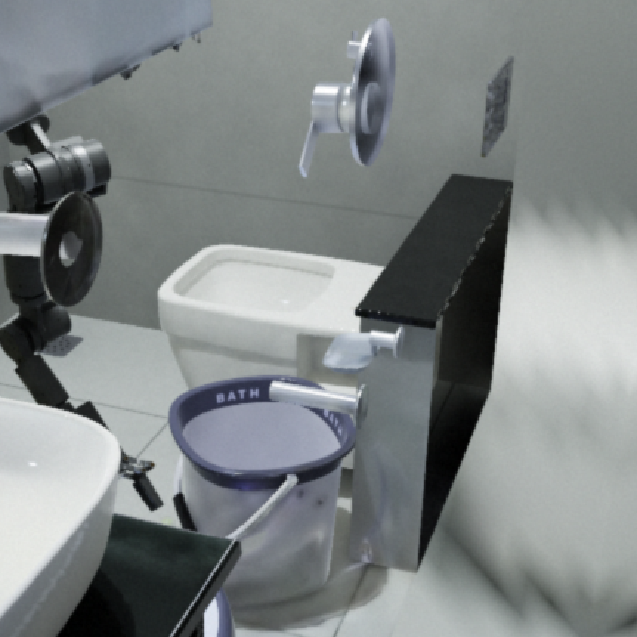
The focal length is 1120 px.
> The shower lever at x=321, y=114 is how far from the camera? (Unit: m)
Roughly 1.31 metres
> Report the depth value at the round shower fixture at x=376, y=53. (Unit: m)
Roughly 1.32 metres
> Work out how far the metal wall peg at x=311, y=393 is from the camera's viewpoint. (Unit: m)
Roughly 1.51 metres
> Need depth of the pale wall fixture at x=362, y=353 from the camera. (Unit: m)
Roughly 1.70 metres
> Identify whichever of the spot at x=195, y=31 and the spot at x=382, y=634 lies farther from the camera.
The spot at x=382, y=634
